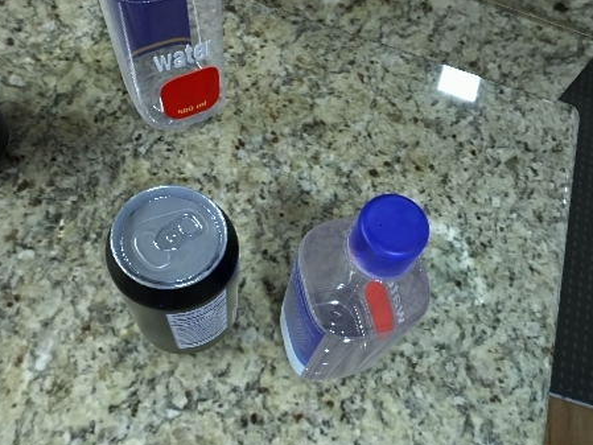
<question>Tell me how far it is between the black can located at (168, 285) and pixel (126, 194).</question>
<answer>17.5 cm</answer>
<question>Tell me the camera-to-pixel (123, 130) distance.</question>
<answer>44.0 cm</answer>
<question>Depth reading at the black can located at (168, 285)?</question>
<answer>26.0 cm</answer>
